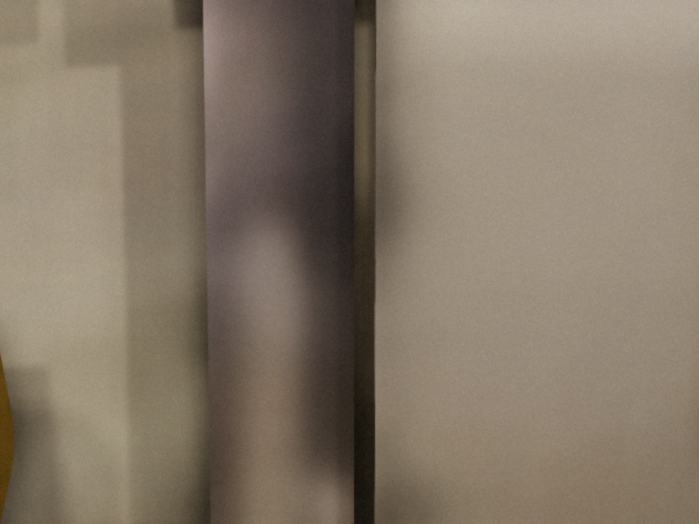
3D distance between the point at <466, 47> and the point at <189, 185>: 34 mm
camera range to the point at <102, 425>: 93 mm
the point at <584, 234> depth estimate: 71 mm
